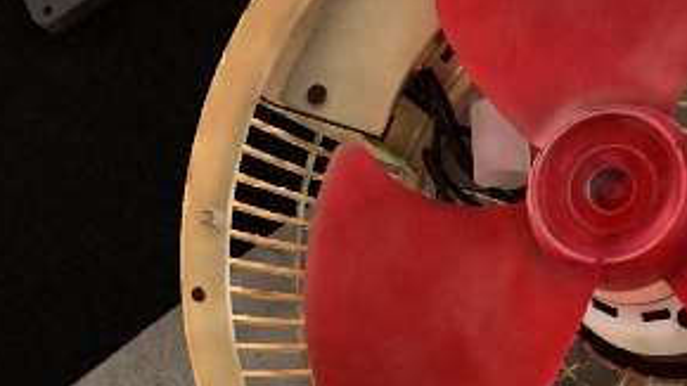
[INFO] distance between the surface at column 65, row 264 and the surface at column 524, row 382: 18 in
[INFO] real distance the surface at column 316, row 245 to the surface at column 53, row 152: 15 in
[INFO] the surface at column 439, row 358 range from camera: 28 in
